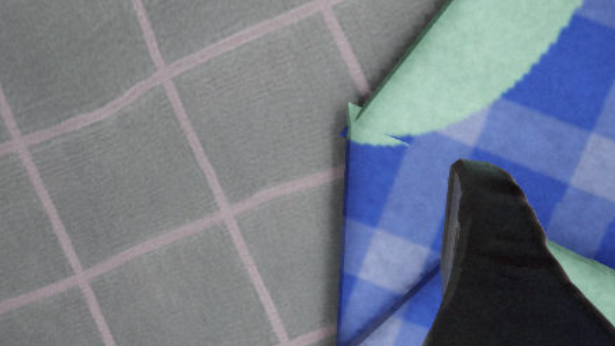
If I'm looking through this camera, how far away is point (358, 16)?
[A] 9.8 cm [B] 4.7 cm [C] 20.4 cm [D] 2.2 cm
[C] 20.4 cm
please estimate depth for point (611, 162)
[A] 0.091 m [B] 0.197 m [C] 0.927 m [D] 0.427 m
[B] 0.197 m
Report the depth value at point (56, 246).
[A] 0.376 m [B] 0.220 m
[B] 0.220 m
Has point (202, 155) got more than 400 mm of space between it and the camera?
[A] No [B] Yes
[A] No
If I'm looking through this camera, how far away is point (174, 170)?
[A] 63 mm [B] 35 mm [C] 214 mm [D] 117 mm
[C] 214 mm
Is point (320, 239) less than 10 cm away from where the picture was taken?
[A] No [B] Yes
[A] No
